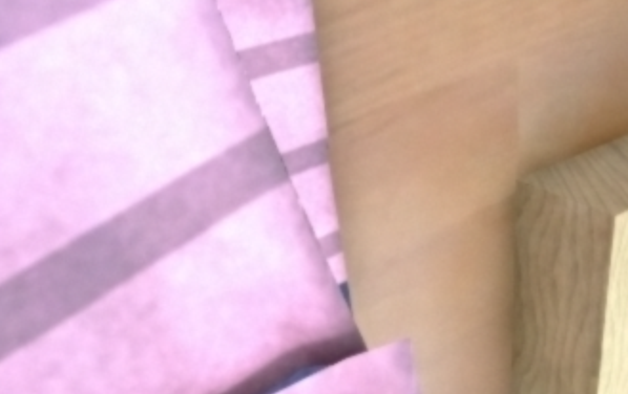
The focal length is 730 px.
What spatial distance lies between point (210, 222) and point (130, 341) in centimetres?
1.7

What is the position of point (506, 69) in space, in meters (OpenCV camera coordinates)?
(0.058, -0.037, 0.217)

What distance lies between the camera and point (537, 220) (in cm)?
23.0

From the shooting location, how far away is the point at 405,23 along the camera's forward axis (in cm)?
19.2

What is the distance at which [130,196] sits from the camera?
8.3cm

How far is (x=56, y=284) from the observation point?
0.079 meters

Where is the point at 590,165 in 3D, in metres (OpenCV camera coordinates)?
(0.093, -0.010, 0.237)

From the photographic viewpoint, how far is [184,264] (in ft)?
0.288

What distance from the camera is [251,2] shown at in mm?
161

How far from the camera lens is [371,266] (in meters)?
0.210

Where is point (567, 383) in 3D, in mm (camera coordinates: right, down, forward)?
(88, 64, 238)

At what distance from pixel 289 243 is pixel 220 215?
0.41 inches

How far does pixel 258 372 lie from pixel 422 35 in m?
0.125

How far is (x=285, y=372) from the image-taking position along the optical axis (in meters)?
0.100

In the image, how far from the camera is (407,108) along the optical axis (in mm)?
200
